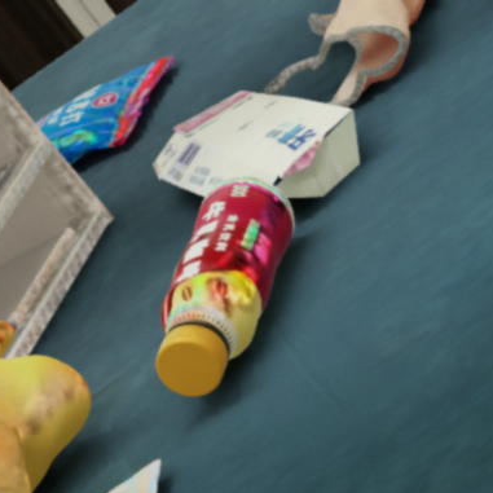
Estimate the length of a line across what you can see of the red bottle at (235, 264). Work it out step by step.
Physical size ≈ 5.3 cm
Edge pixels: (186, 245), (274, 280)
Size in pixels = √((274 - 186)² + (280 - 245)²) = 95 px
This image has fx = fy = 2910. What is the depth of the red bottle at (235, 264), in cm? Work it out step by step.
Distance = focal length × physical size / size in pixels = 2910 × 5.3 / 95 = 162.3 cm
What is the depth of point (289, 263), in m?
1.672
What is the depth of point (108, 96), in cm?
212.9
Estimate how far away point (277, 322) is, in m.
1.609
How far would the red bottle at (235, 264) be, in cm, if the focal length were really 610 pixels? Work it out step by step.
Distance = focal length × physical size / size in pixels = 610 × 5.3 / 95 = 34.0 cm
